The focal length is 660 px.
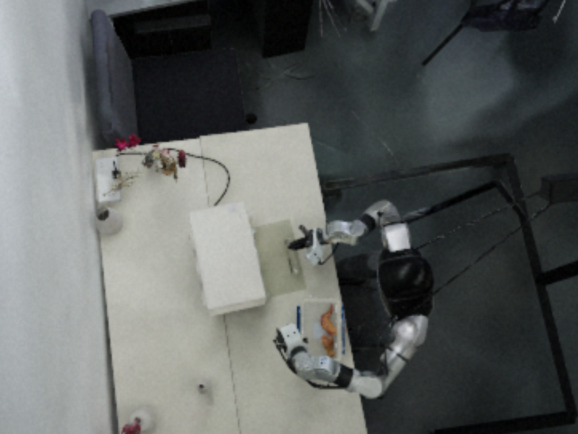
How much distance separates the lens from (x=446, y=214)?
121.95 inches

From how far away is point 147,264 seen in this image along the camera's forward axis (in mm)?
2171

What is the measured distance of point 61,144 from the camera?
1.83 m

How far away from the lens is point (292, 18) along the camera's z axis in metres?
2.92

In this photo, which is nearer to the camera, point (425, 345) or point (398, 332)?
point (398, 332)

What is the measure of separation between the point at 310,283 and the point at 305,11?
4.331ft

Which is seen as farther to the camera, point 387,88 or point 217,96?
point 387,88

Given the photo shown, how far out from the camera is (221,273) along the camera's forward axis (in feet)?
6.55

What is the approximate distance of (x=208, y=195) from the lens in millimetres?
2240

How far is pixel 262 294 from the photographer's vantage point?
1.99m

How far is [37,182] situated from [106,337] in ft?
2.50

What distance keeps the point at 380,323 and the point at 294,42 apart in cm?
149.4

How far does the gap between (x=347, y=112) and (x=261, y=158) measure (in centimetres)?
102.6

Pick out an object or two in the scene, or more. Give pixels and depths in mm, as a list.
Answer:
- white toaster oven [224,238]: 2022 mm
- colourful dried flower bouquet [160,155]: 2078 mm
- white vase [110,228]: 2136 mm
- clear food container [315,305]: 2174 mm

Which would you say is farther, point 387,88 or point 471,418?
point 387,88

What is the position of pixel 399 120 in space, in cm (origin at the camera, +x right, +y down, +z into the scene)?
(53.0, -46.4, 319.5)

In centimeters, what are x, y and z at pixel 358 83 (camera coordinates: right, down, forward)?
(33.7, -64.9, 322.8)

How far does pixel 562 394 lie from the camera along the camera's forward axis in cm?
279.8
